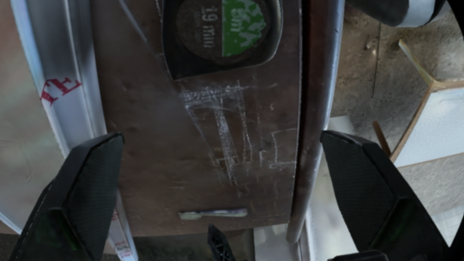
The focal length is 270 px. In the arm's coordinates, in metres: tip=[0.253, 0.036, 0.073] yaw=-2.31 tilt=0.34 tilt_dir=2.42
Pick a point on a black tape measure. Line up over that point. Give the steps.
Black tape measure: at (200, 11)
Spot straight below the gripper: (218, 42)
Gap right in the picture ≈ -0.010 m
Gap up in the picture ≈ 0.020 m
Picture right, in the arm's axes = (cos(yaw), sin(yaw)) = (cos(-2.31), sin(-2.31)) = (-0.674, -0.739)
Picture up, in the arm's axes = (-sin(yaw), cos(yaw)) = (0.739, -0.674)
Move = gap right × picture right + gap up × picture up = -0.010 × (-0.674, -0.739) + 0.020 × (0.739, -0.674) = (0.022, -0.006) m
New position = tip + move = (0.253, 0.036) + (0.022, -0.006) = (0.275, 0.030) m
Length of the move = √(0.022² + (-0.006)²) = 0.023 m
Lined up before the move (within 0.02 m)? 0.023 ≥ 0.02, so no
